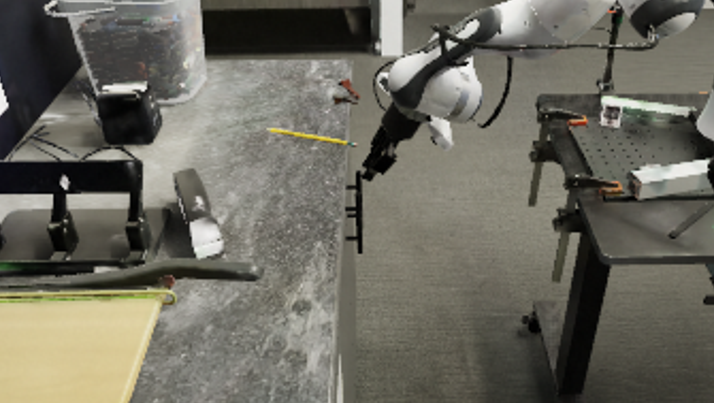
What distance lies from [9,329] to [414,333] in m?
1.363

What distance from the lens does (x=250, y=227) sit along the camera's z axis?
1123 millimetres

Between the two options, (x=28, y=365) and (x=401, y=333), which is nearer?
(x=28, y=365)

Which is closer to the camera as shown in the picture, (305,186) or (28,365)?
(28,365)

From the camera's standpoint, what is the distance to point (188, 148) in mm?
1325

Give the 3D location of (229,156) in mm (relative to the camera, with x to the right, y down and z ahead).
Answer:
(-232, -84, 1296)

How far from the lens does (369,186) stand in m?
2.723

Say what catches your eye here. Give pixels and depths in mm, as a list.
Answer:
- black electric pencil sharpener (128, 118): 1301 mm
- black hole punch (139, 244): 1039 mm

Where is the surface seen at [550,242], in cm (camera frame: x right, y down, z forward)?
(68.1, 14.0, 240.9)

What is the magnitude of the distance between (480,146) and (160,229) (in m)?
2.034

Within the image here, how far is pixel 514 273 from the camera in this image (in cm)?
228.4

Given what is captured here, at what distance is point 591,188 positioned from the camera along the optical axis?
127.9cm

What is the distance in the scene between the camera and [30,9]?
1.406 meters

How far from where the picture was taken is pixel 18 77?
136.1 cm

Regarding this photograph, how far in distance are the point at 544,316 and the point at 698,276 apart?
2.088 ft

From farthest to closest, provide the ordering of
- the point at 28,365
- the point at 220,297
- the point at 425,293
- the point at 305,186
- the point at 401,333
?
the point at 425,293, the point at 401,333, the point at 305,186, the point at 220,297, the point at 28,365

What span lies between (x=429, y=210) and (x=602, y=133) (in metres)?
1.168

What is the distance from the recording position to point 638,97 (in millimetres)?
1615
